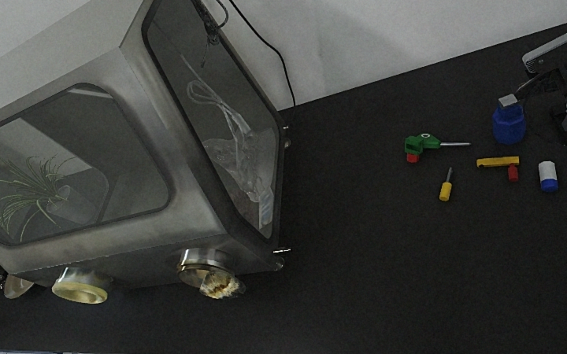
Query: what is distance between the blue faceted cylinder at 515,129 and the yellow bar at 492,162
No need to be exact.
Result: Approx. 3 in
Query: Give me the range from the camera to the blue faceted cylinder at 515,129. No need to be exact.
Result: Approx. 29 in
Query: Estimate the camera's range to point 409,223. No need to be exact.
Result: Approx. 30 in
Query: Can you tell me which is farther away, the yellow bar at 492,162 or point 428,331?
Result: The yellow bar at 492,162
